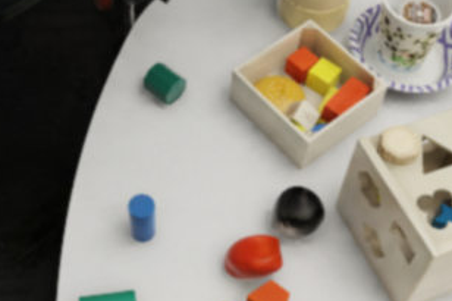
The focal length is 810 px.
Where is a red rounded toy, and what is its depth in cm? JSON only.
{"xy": [254, 254], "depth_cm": 84.7}
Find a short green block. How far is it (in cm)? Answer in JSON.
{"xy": [165, 77], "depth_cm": 100.0}
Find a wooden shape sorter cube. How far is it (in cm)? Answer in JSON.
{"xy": [424, 251], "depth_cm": 74.9}
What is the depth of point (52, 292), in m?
1.603
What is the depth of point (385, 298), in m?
0.861
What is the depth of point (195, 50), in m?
1.074
